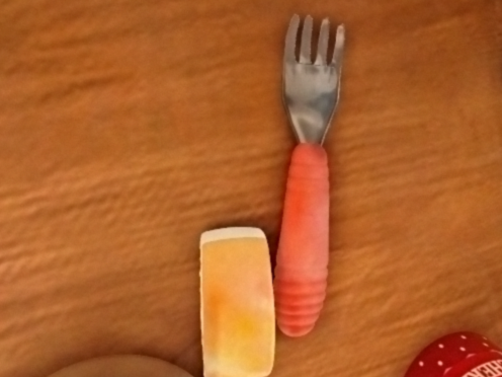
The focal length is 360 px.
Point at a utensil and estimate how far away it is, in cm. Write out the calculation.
Location: (313, 85)
Opposite edges: (292, 336), (312, 63)
Apparent size = √((312 − 292)² + (336 − 63)²) = 274 px
Real size ≈ 11.4 cm
Distance from the camera = focal length × real size / apparent size = 360 × 11.4 / 274 = 15.0 cm
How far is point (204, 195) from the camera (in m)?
0.148
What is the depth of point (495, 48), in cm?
17.7
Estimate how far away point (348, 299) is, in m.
0.167
